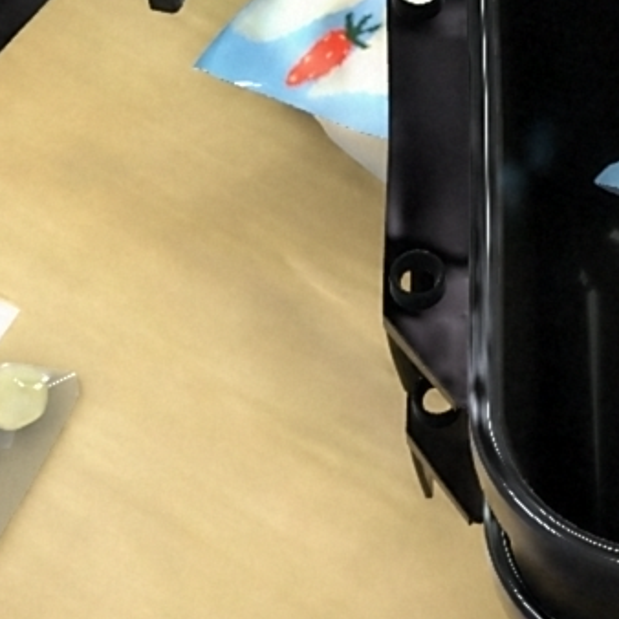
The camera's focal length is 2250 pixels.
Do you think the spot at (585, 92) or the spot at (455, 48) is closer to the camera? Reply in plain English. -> Between the spot at (585, 92) and the spot at (455, 48), the one closer to the camera is the spot at (455, 48).
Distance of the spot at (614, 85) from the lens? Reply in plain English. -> Looking through the camera, the spot at (614, 85) is about 56.2 cm away.
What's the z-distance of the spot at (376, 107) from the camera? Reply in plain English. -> Looking through the camera, the spot at (376, 107) is about 64.2 cm away.
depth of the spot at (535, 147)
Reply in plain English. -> Looking through the camera, the spot at (535, 147) is about 55.8 cm away.
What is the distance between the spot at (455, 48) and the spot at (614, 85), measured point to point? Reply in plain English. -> The 3D distance between the spot at (455, 48) and the spot at (614, 85) comes to 12.6 cm.
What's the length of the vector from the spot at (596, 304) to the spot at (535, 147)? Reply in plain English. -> The segment joining the spot at (596, 304) and the spot at (535, 147) has a length of 5.7 cm.
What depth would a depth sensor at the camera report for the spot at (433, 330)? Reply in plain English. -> In this image, the depth of the spot at (433, 330) is roughly 41.4 cm.
